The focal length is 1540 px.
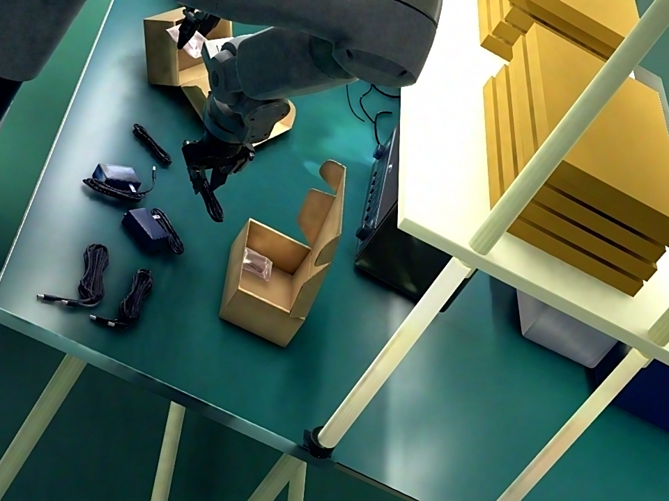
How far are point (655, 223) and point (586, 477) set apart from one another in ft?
1.789

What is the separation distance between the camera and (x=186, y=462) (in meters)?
2.917

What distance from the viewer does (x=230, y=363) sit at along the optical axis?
1.978 metres

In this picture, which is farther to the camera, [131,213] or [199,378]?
[131,213]

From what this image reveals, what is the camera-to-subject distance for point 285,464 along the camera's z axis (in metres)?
2.022

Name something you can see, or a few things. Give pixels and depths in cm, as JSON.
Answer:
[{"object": "black cable", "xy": [205, 188], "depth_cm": 206.7}, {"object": "brown cardboard box", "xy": [295, 278], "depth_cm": 217.1}, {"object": "power adapter", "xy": [125, 184], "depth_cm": 210.9}, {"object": "clear plastic bag", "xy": [263, 264], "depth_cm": 213.7}]

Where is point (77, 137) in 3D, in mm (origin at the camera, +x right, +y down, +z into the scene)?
(-361, -159, 2167)

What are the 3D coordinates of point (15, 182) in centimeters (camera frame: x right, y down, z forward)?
(-67.5, -14.4, 326.8)

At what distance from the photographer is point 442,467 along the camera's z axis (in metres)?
2.050

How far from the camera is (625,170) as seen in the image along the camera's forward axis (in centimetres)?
182.5

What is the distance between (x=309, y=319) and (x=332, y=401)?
5.96 inches

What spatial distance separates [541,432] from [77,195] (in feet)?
2.459

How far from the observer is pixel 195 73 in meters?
2.422

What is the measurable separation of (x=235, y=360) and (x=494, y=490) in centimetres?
39.8

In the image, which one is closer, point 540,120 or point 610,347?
point 540,120

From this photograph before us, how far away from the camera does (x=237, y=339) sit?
202.2 centimetres

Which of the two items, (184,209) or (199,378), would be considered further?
(184,209)

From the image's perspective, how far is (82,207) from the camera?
205.6 centimetres
